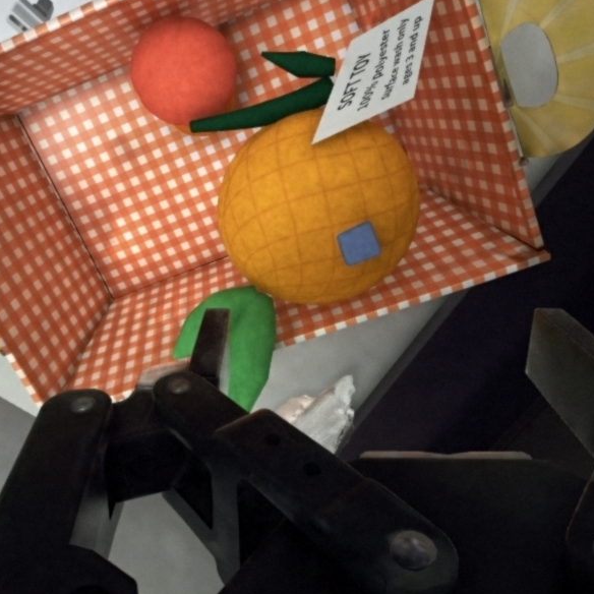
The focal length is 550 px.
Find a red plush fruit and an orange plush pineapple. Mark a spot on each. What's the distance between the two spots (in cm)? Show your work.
Red plush fruit: at (185, 66), depth ≈ 24.9 cm
Orange plush pineapple: at (285, 223), depth ≈ 23.1 cm
Offset in the image plane ≈ 8.4 cm
Depth offset = 24.9 - 23.1 = 1.8 cm
Straight-line distance = √(offset in the image plane² + depth offset²) = √(8.4² + 1.8²) = 8.6 cm
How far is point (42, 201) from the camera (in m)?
0.332
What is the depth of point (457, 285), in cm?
26.3
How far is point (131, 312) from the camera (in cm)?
34.9
